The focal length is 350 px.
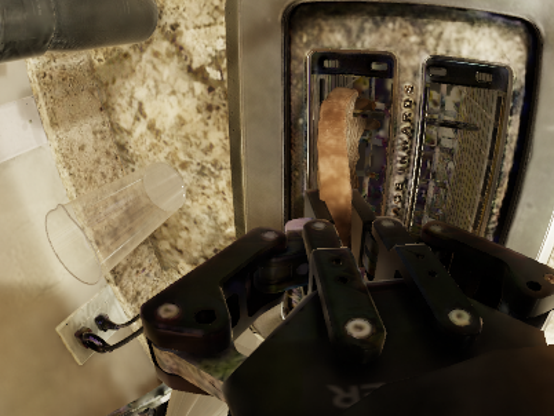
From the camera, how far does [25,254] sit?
0.36 m

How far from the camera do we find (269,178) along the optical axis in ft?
0.58

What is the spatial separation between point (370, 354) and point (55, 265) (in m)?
0.46

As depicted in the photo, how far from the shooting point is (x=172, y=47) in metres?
0.37

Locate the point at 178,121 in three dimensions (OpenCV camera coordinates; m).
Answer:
(-0.125, -0.109, 0.419)

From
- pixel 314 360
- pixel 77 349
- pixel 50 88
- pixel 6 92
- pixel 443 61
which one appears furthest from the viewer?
pixel 77 349

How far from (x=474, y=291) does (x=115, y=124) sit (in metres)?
0.49

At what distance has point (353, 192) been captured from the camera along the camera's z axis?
16.1 centimetres

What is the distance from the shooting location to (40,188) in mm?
381

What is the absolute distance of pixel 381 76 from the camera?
0.512ft

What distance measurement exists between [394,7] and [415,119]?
0.05 meters

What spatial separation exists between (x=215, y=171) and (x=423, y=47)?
33.4 centimetres

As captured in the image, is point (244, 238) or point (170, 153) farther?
point (170, 153)

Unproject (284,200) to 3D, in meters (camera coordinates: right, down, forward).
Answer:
(0.004, -0.004, 0.182)

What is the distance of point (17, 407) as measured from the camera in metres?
0.31

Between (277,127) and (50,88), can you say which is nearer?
(277,127)

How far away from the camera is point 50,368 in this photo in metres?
0.36
